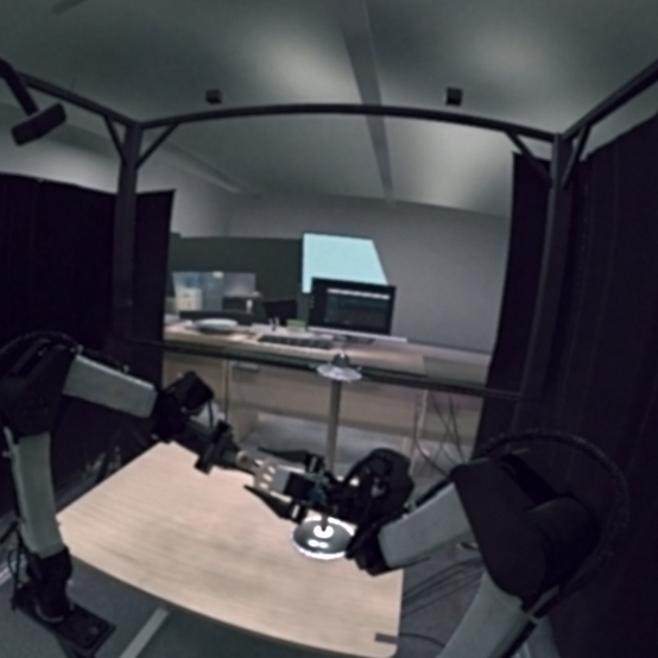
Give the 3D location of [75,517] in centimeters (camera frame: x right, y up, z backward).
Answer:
(-60.4, -42.1, -69.7)

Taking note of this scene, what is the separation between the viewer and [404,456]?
0.481 m

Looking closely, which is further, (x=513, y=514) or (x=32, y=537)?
(x=32, y=537)

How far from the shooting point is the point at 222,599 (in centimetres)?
56.1

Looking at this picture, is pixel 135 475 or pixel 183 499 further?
pixel 135 475

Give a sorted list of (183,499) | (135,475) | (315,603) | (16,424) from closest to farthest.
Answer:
1. (16,424)
2. (315,603)
3. (183,499)
4. (135,475)

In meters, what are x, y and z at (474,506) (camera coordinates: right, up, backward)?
(0.117, -0.139, -0.270)

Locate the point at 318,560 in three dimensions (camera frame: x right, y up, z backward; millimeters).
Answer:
(-23, -481, -709)

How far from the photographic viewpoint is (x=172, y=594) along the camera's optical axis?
54.8 cm

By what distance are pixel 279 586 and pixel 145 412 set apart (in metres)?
0.412

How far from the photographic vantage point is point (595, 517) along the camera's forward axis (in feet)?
0.785

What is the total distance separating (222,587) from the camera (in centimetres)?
59.2

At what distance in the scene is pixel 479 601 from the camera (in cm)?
26.5

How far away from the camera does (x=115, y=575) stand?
55.8 cm

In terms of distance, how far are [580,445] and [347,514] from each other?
0.347m

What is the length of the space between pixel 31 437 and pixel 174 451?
2.536 ft

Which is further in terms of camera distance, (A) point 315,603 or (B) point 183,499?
(B) point 183,499

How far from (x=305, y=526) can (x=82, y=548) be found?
20.19 inches

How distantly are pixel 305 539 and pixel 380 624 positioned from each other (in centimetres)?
26.9

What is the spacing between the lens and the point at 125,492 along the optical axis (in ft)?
2.772

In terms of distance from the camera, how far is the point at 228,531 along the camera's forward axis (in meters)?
0.768

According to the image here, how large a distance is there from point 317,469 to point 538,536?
33.2cm

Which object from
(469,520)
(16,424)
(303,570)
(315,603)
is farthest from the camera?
(303,570)
